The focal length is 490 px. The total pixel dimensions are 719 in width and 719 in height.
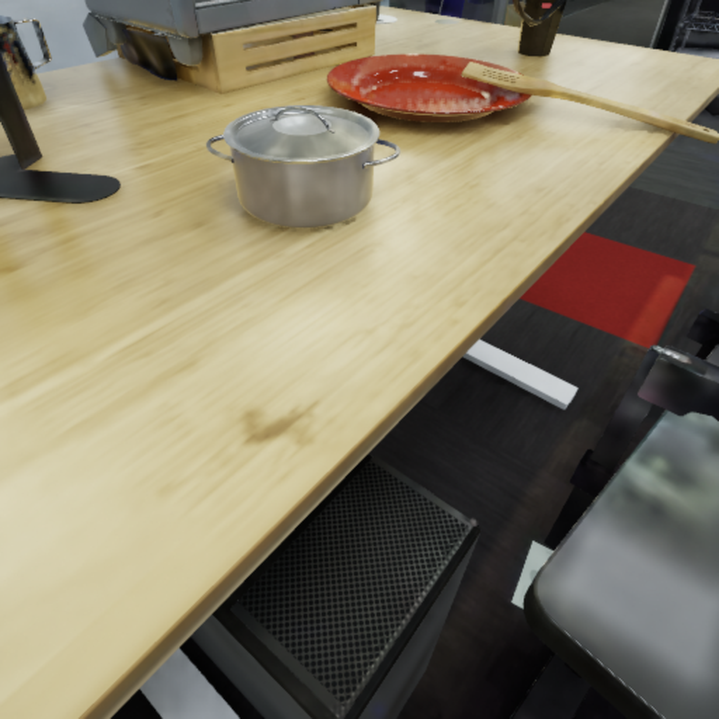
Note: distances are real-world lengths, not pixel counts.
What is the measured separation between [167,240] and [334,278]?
13.7cm

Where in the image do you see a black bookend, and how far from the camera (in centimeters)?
[13, 183], 43.1 centimeters

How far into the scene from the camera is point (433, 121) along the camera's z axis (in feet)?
1.846

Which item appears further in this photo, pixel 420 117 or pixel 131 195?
pixel 420 117

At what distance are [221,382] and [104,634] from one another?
0.126 m

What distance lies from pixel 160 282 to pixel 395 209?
0.199 metres

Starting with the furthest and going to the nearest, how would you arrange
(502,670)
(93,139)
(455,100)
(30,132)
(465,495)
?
(465,495), (502,670), (455,100), (93,139), (30,132)

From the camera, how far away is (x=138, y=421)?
246mm

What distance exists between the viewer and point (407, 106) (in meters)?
0.604

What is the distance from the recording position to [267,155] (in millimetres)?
355

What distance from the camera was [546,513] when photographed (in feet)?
3.528

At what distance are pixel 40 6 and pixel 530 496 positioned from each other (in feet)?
4.328

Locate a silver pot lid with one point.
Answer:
[295, 131]

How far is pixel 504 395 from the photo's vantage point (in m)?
1.330

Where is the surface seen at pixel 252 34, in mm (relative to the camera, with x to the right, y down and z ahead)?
(-137, -414, 622)

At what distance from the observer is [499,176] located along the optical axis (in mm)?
466

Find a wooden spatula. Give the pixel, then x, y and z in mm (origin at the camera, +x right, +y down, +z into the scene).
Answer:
(502, 79), at (170, -335, 583)

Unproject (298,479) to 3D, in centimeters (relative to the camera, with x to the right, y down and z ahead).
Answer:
(-2.8, 5.5, 22.4)

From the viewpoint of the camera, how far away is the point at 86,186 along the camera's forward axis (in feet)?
1.411

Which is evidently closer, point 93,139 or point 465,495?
point 93,139
